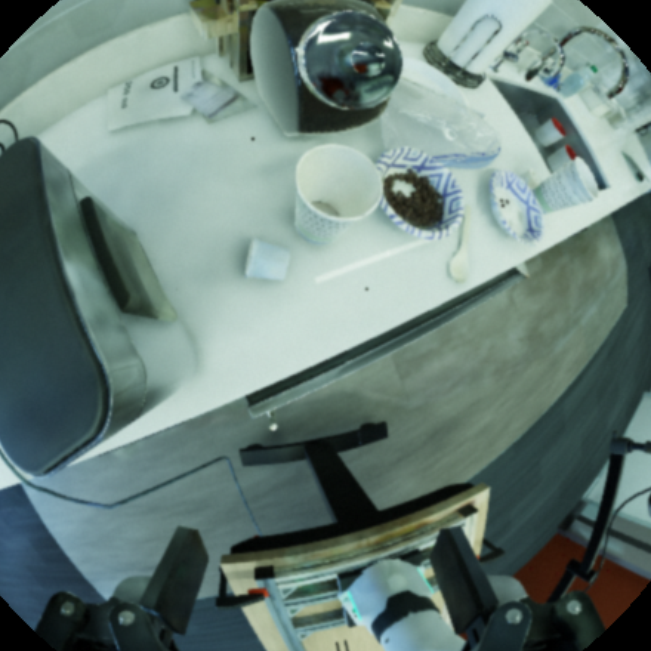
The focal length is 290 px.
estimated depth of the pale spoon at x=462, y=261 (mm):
402
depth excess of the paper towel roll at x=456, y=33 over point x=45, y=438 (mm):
240
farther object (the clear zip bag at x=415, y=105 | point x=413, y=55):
point x=413, y=55
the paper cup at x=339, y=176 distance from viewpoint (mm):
300
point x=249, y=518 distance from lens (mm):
1114
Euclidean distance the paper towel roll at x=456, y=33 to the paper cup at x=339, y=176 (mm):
526
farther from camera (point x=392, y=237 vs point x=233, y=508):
point x=233, y=508
